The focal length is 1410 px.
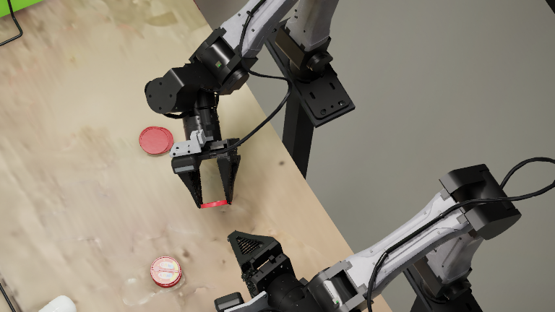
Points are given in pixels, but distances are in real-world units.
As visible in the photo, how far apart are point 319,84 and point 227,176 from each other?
13.80 inches

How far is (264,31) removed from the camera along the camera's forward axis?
217.0 cm

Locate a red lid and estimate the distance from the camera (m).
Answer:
(163, 265), 2.347 m

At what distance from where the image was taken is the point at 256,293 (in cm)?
209.8

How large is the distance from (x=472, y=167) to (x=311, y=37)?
45.5 cm

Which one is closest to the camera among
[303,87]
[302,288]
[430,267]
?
[302,288]

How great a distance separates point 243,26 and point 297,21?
18.2cm

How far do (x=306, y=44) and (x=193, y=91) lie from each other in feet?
0.819

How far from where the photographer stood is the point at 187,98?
2.175 meters

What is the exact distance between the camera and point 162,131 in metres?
2.444

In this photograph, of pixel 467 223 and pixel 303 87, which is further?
pixel 303 87

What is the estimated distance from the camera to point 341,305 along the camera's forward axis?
196.0 centimetres

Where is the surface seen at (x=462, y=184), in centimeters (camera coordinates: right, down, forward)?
(25.6, 3.9, 194.4)

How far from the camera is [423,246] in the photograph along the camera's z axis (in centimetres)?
194.6

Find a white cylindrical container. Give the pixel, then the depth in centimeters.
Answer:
[59, 304], 228.0 centimeters

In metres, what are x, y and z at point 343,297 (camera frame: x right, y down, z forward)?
(0.092, 0.198, 1.964)

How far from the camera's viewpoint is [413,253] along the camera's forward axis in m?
1.949

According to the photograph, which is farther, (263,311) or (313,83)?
(313,83)

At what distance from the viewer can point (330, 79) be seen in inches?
98.16
